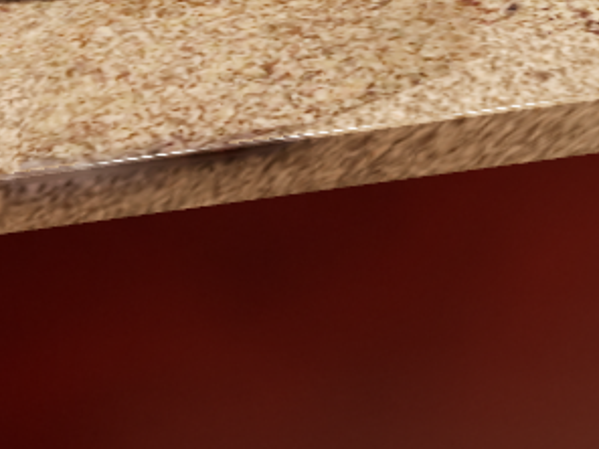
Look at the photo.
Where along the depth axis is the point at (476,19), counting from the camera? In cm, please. 30.8 centimeters.
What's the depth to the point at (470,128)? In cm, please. 27.4 centimeters.
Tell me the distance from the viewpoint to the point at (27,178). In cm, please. 26.4 centimeters.
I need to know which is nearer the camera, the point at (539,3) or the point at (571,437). The point at (539,3).
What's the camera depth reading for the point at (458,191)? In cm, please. 35.8 centimeters.
